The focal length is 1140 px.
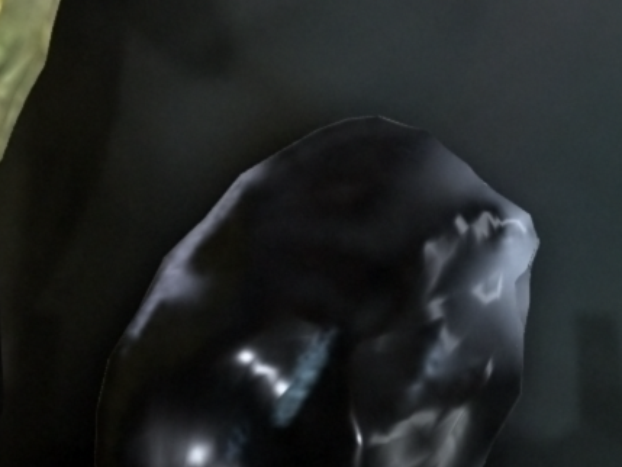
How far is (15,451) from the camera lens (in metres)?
0.184

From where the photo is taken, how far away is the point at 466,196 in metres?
0.190

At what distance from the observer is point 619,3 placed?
0.213m

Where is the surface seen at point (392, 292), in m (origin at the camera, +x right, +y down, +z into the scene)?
(0.013, 0.009, 0.182)

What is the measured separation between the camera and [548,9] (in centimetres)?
21.2

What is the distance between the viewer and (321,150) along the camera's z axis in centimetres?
19.2

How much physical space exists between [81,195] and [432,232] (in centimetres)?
6.1

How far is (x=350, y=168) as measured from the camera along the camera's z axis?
0.625 ft

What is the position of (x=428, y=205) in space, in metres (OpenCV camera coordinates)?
(0.019, -0.005, 0.188)

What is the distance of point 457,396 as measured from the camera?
0.583 feet

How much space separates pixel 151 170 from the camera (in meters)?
0.199

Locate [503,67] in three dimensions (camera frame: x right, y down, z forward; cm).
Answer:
(3.5, -3.0, 20.8)

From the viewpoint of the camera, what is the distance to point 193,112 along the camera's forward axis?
203mm
